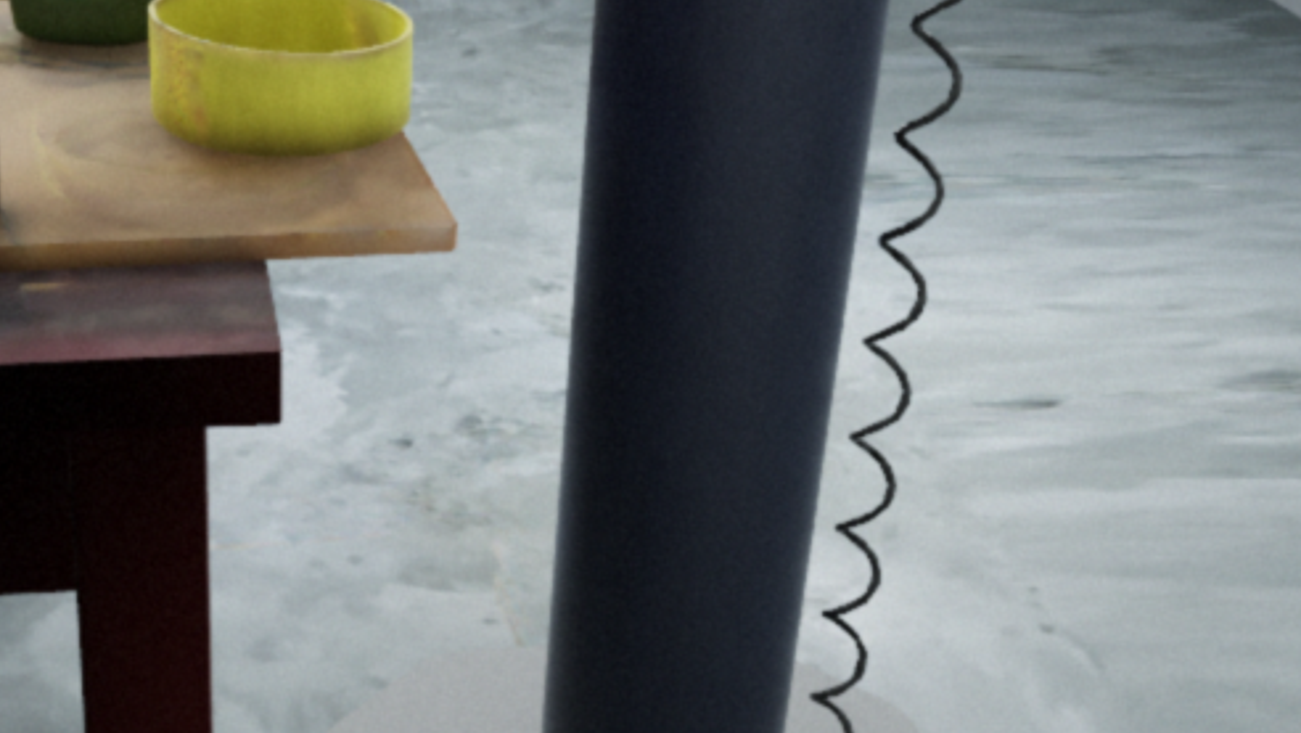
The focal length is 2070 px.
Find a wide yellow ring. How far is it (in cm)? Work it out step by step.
Pixel: (257, 91)
Opposite edges: (150, 67), (412, 67)
Span in pixels = 412 - 150 = 262 px
True span: about 10.8 cm
Distance = focal length * true span / span in pixels = 2070 * 10.8 / 262 = 85.3 cm
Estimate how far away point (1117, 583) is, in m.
1.98
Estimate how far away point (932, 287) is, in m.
2.56
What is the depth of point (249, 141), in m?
0.83
